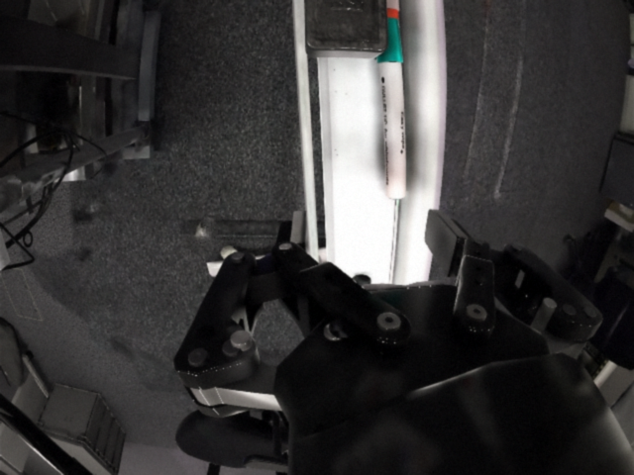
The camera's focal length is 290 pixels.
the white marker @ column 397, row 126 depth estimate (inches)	8
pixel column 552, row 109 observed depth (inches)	41
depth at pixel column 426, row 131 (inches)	8
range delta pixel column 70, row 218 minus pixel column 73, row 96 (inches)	17
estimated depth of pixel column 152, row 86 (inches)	28
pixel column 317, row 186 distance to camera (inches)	41
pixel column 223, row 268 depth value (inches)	4
